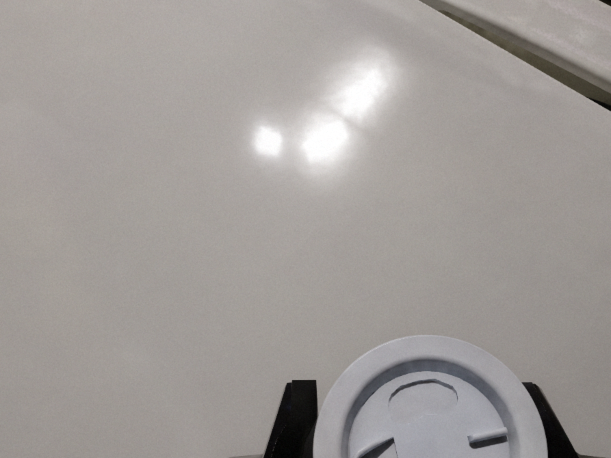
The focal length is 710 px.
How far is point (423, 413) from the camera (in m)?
0.128
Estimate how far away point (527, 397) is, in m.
0.127
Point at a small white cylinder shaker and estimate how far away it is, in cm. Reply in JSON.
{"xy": [393, 449], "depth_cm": 12.5}
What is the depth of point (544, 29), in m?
0.332
